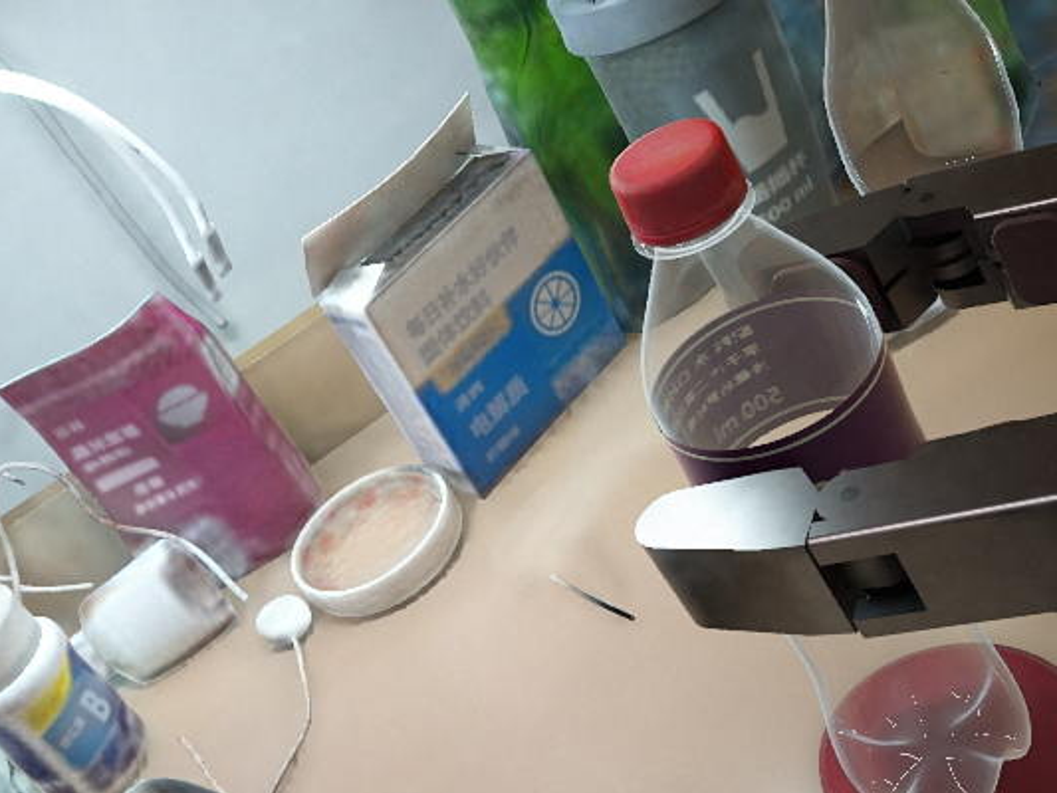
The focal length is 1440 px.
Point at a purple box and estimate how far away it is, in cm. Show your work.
Pixel: (163, 401)
Edges: (101, 507), (245, 379)
Size in the image = sqrt((245 - 101)**2 + (507 - 379)**2) = 193 px
Actual size ~ 10.8 cm
Depth = focal length * actual size / size in the image = 1440 * 10.8 / 193 = 80.6 cm
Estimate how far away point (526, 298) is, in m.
0.739
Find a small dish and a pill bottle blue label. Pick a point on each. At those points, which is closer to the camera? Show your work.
Small dish: pixel (385, 532), depth ~ 75.6 cm
Pill bottle blue label: pixel (38, 716), depth ~ 68.5 cm
Depths: 68.5 < 75.6
Closer: pill bottle blue label
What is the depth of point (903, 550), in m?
0.331
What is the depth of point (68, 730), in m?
0.696
